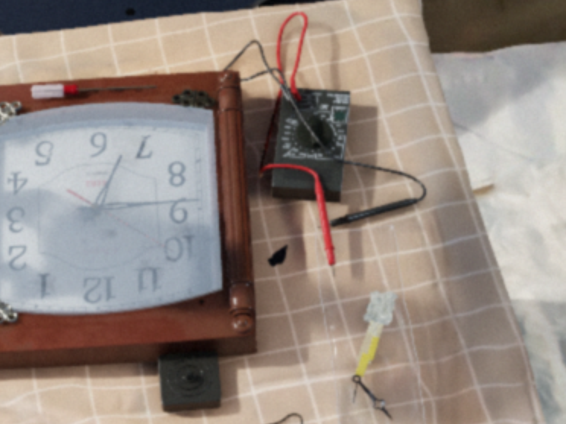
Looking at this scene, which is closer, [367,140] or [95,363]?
[95,363]

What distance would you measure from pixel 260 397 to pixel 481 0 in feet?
3.80

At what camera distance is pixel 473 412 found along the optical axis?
185.3cm

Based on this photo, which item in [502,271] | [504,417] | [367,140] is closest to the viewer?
[504,417]

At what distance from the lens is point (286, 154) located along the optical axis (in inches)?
78.95

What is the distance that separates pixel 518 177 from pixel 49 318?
3.187 ft

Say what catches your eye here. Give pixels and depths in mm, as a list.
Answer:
- small black square box [195,370]: 1869 mm
- black digital multimeter [289,149]: 2009 mm
- clear plastic bag [381,365]: 1875 mm
- brown square wall clock [82,268]: 1911 mm

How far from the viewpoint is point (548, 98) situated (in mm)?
2763

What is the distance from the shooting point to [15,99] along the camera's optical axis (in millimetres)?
2034

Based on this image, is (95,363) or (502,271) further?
(502,271)

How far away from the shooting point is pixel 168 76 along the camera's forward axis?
204.6cm

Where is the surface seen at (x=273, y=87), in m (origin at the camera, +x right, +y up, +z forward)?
(-0.010, 0.130, 2.084)

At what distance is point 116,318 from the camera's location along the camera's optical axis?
1.88 m

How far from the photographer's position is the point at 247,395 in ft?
6.13

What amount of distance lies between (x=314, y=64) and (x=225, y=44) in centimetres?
9.8

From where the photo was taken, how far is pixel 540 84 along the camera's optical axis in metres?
2.77

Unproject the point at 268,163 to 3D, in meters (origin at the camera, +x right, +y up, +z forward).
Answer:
(-0.015, 0.049, 2.027)

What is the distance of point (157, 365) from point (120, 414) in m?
0.06
